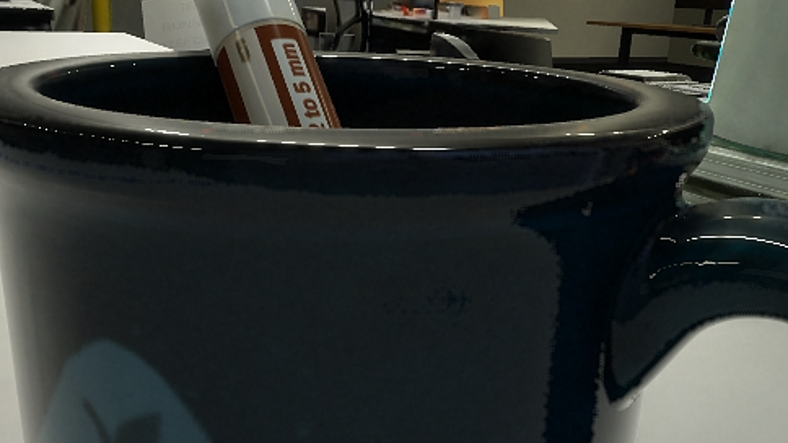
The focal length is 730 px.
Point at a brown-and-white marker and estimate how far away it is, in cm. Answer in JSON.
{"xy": [280, 69], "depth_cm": 12.3}
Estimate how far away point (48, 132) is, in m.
0.066
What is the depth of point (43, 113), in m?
0.069
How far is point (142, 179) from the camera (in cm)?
6.3
